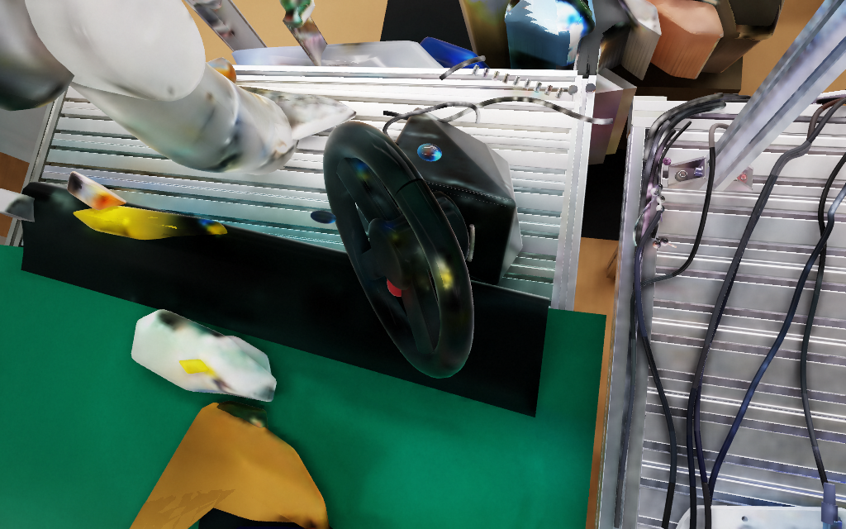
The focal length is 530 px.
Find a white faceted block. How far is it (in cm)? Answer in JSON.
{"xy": [150, 346], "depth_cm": 75.2}
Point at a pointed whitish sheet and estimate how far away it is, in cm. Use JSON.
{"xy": [303, 121], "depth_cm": 77.9}
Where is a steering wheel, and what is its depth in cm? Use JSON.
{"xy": [453, 177], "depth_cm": 60.6}
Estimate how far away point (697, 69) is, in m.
1.054
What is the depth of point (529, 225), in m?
0.712
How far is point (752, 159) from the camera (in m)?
0.536
